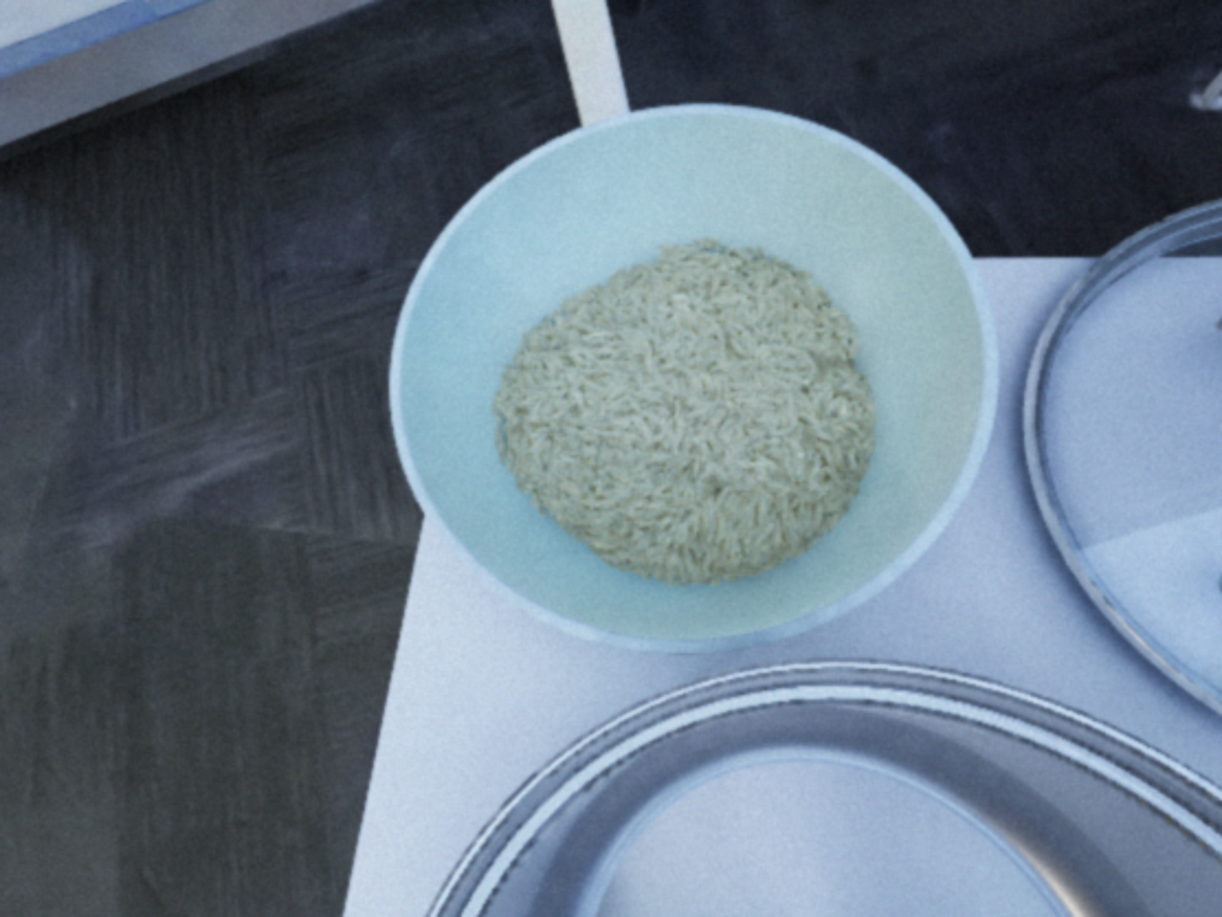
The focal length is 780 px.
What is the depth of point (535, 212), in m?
0.242
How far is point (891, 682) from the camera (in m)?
0.144
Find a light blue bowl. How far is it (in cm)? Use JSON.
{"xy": [737, 179], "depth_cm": 23.7}
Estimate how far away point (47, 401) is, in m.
1.152
